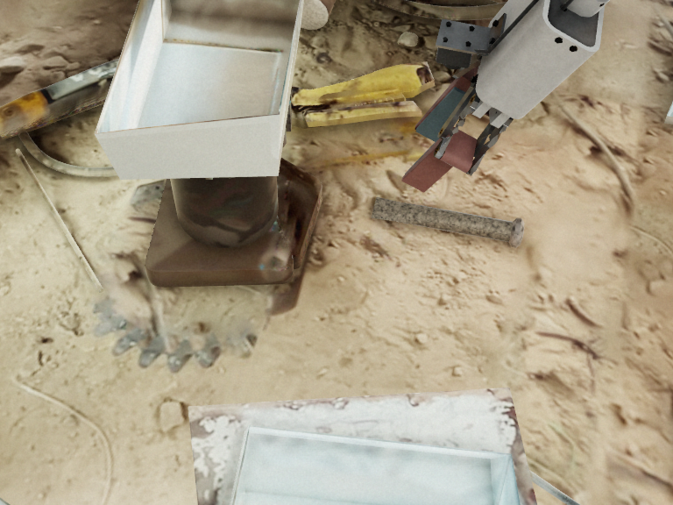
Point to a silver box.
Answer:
(237, 62)

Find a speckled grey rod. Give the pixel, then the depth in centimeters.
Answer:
(431, 214), 91.5 centimeters

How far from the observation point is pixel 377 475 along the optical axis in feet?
2.099

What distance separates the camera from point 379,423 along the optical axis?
0.666 m

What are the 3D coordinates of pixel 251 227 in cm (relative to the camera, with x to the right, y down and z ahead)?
(-6.9, -2.0, 86.1)

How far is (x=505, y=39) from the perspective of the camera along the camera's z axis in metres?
0.705

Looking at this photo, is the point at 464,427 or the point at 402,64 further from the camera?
the point at 402,64

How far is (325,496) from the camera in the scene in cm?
62.9

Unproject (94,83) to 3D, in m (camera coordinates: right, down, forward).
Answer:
(-0.222, -0.154, 0.967)

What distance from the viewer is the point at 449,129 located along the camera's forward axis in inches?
29.78

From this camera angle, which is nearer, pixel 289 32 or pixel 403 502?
pixel 403 502

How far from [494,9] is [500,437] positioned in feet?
1.781

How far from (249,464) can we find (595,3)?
1.170 feet

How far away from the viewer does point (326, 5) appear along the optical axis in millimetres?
1043

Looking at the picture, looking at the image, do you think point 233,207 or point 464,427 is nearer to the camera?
point 464,427

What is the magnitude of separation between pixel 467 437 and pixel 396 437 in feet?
0.146

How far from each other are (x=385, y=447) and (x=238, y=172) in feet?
0.705

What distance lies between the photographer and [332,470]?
0.641 metres

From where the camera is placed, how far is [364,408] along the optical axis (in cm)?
67.3
